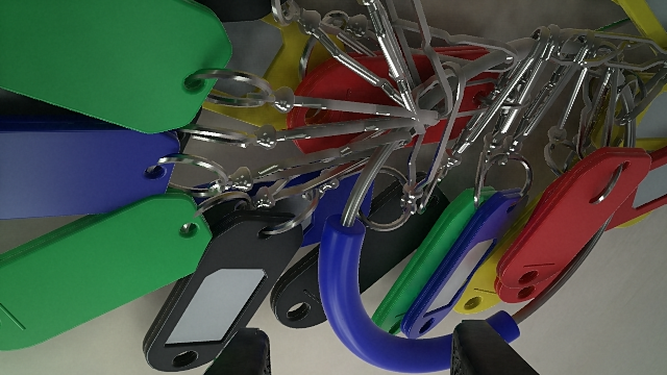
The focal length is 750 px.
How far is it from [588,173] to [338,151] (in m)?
0.06

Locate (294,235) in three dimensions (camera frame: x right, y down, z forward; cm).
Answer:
(-0.8, 1.0, 14.9)

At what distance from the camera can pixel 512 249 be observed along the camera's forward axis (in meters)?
0.18

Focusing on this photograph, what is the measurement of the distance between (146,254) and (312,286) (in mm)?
45

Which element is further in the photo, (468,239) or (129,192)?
(468,239)

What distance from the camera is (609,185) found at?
6.49 inches

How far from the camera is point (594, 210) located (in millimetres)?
176

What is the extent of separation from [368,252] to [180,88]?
72 mm

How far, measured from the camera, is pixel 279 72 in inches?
5.07

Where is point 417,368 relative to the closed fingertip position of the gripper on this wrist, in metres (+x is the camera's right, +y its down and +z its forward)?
(0.014, 0.011, 0.051)

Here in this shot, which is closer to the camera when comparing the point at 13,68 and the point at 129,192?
the point at 13,68

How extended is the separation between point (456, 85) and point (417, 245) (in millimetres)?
52

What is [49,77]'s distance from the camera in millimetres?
102

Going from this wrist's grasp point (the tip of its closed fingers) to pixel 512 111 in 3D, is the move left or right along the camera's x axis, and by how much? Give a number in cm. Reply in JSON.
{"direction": "right", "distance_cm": 3.2}

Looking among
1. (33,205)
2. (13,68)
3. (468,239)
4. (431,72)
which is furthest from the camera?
(468,239)

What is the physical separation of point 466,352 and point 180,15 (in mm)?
63

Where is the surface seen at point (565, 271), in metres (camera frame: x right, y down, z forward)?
(0.059, 0.021, 0.193)

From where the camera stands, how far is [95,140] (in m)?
0.11

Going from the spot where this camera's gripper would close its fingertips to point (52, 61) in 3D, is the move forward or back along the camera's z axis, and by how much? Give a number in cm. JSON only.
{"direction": "back", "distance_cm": 2.3}

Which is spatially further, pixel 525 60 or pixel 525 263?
pixel 525 263

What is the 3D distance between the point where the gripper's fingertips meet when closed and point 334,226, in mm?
30

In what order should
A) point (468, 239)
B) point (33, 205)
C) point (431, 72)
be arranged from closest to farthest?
1. point (33, 205)
2. point (431, 72)
3. point (468, 239)

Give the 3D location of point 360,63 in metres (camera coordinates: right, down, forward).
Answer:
(0.005, -0.022, 0.131)

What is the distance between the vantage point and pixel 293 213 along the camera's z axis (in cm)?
15.3

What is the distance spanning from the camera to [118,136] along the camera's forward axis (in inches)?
4.51

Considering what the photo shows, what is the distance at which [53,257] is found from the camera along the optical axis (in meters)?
0.13
